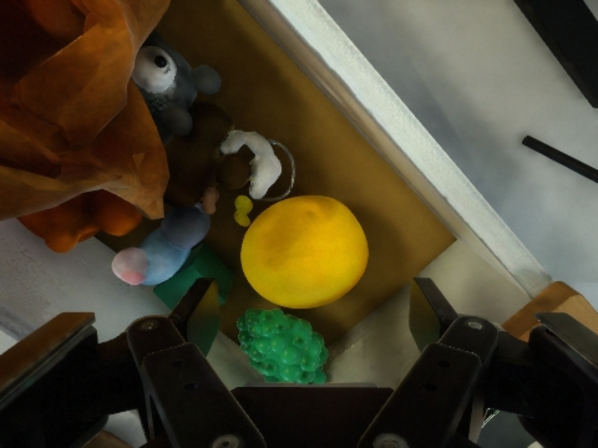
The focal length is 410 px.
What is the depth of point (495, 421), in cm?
18.4
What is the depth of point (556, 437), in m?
0.102
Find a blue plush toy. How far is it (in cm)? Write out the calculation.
Pixel: (143, 260)
Endpoints: (152, 231), (180, 266)
Span in pixels = √((180 - 152)² + (266 - 231)²) = 45 px
Physical span ≈ 2.4 cm
Depth = focal length × physical span / span in pixels = 410 × 2.4 / 45 = 21.9 cm
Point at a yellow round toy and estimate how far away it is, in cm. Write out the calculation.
Pixel: (315, 255)
Endpoints: (244, 272), (363, 232)
Span in pixels = √((363 - 244)² + (272 - 232)²) = 126 px
Physical span ≈ 6.2 cm
Depth = focal length × physical span / span in pixels = 410 × 6.2 / 126 = 20.2 cm
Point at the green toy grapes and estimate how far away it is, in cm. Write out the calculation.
Pixel: (273, 357)
Endpoints: (240, 343), (326, 348)
Span in pixels = √((326 - 240)² + (348 - 343)²) = 86 px
Physical span ≈ 5.1 cm
Depth = focal length × physical span / span in pixels = 410 × 5.1 / 86 = 24.3 cm
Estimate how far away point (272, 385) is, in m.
0.092
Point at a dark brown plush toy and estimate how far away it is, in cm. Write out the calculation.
Pixel: (189, 182)
Endpoints: (170, 139), (266, 201)
Span in pixels = √((266 - 170)² + (201 - 139)²) = 114 px
Physical span ≈ 5.4 cm
Depth = focal length × physical span / span in pixels = 410 × 5.4 / 114 = 19.4 cm
